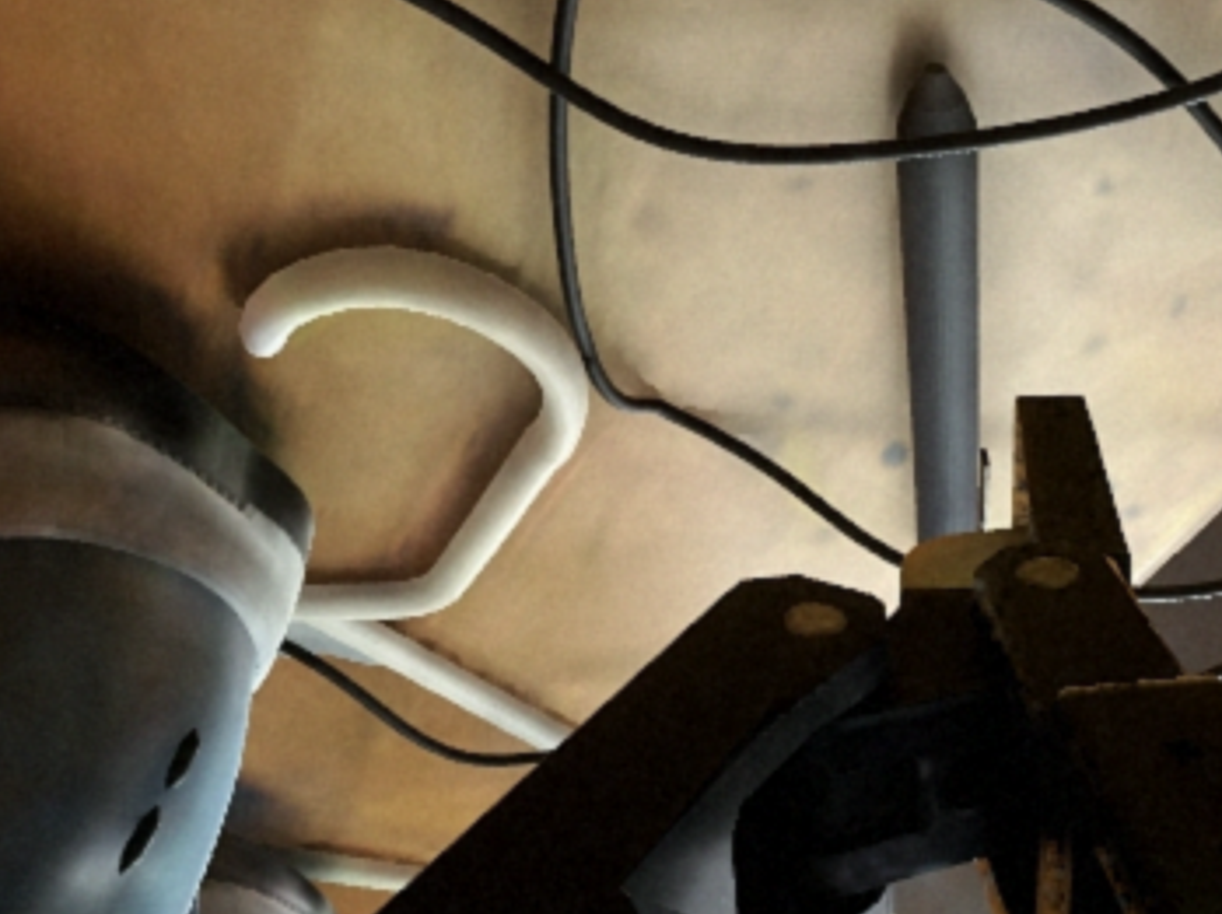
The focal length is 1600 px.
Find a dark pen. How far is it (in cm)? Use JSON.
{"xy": [936, 292], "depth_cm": 24.3}
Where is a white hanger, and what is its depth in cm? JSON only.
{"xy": [495, 306], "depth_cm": 24.4}
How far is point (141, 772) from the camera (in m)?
0.216
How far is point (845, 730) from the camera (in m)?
0.115
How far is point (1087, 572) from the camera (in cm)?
12.3
